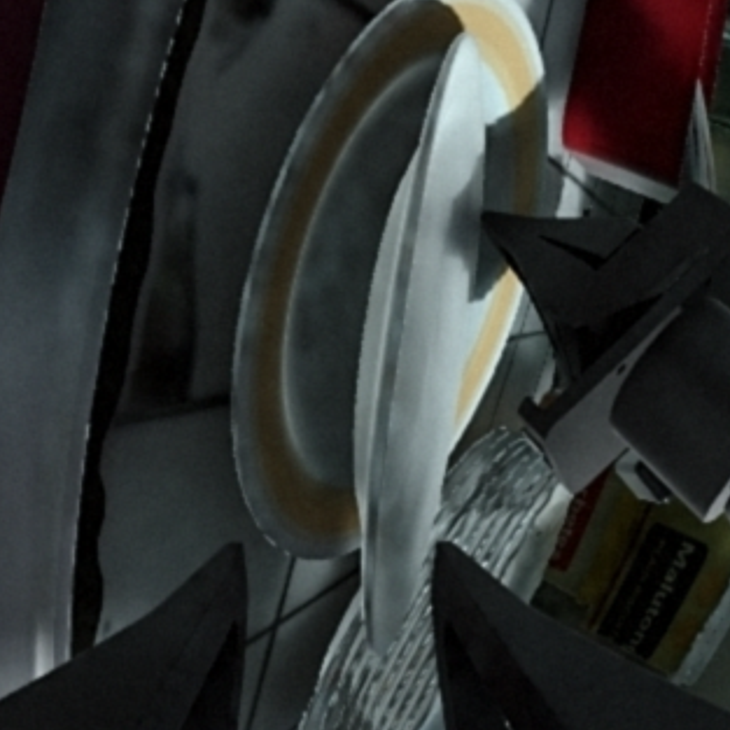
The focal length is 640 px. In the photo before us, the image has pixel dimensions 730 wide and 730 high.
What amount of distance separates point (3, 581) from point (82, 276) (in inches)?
2.64

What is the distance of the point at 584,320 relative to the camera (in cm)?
18.6

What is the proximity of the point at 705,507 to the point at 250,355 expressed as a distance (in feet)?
0.447

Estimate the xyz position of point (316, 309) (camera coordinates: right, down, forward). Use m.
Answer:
(-0.014, -0.016, 0.179)

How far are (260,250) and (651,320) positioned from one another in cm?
11.7

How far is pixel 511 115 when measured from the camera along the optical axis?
231 millimetres

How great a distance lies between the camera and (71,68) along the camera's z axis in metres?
0.090

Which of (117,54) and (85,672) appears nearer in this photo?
(85,672)

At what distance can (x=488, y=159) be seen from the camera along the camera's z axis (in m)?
0.245

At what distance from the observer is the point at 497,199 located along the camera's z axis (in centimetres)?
26.2

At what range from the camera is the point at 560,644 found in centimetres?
6.8

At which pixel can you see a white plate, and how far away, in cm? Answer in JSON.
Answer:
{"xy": [441, 253], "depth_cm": 22.9}

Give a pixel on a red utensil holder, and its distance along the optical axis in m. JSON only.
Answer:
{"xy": [621, 61], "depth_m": 0.301}

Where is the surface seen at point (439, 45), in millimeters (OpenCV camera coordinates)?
(22, -90, 165)

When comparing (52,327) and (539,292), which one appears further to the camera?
(539,292)

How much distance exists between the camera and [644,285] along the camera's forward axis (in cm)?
18.4

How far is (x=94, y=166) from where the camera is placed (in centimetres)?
10.2

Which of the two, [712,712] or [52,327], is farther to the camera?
[52,327]

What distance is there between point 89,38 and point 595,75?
0.300 metres
